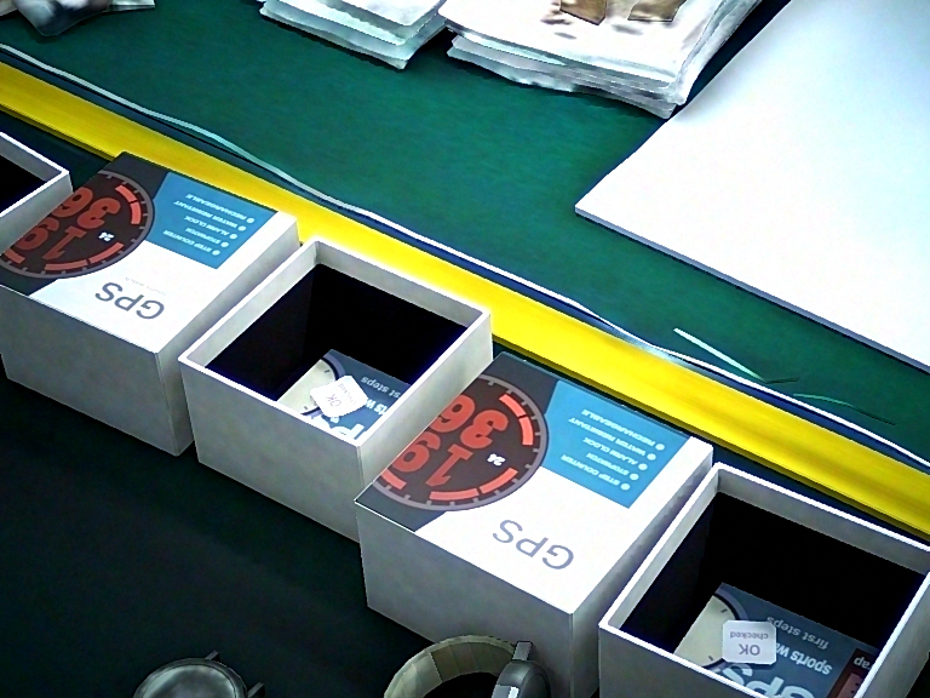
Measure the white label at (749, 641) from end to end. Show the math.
Physical size ≈ 2.0 cm
Edge pixels: (722, 640), (776, 643)
Size in the image = √((776 − 722)² + (643 − 640)²) = 54 px
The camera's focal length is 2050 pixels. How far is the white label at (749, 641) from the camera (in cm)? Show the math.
Distance = focal length × physical size ÷ size in the image = 2050 × 2.0 ÷ 54 = 75.9 cm
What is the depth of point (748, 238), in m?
0.964
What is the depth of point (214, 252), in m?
0.891
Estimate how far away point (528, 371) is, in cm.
82.8
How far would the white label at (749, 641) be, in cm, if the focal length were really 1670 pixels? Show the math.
Distance = focal length × physical size ÷ size in the image = 1670 × 2.0 ÷ 54 = 61.9 cm
